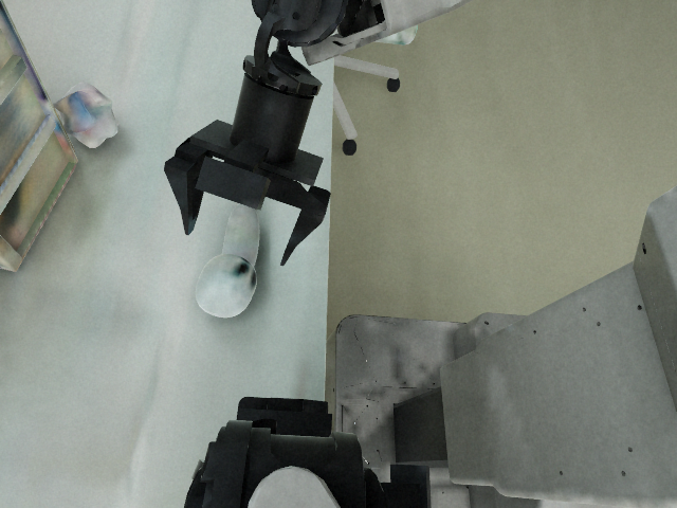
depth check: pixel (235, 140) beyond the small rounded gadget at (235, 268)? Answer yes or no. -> no
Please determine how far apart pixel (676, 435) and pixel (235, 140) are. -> roughly 39.1 centimeters
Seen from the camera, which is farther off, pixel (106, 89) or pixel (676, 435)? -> pixel (106, 89)
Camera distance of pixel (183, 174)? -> roughly 36.1 centimeters
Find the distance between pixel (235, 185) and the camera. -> roughly 29.4 centimeters
